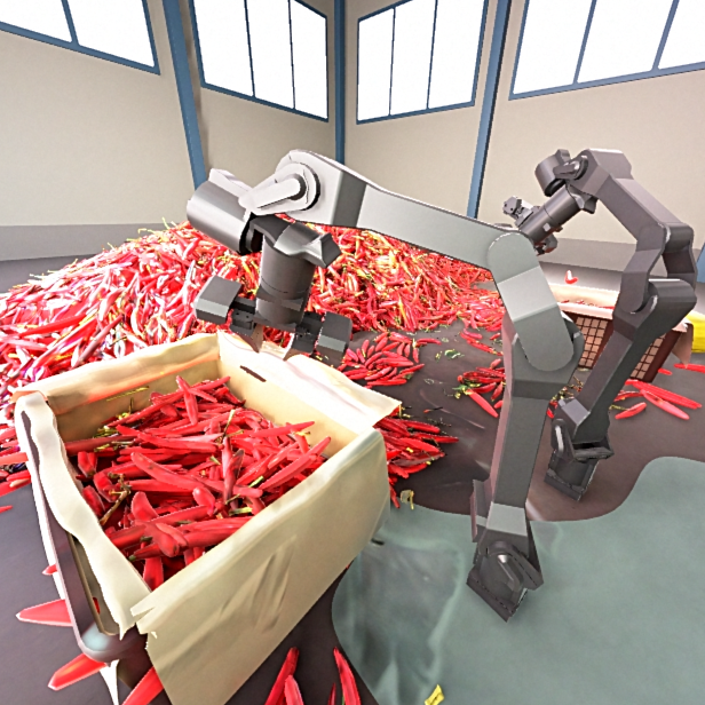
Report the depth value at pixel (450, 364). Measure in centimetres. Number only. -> 106.1
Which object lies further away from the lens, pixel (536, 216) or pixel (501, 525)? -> pixel (536, 216)
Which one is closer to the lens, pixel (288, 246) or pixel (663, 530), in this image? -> pixel (288, 246)
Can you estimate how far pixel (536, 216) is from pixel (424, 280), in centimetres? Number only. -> 86.9
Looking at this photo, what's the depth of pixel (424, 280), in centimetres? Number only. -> 145.5
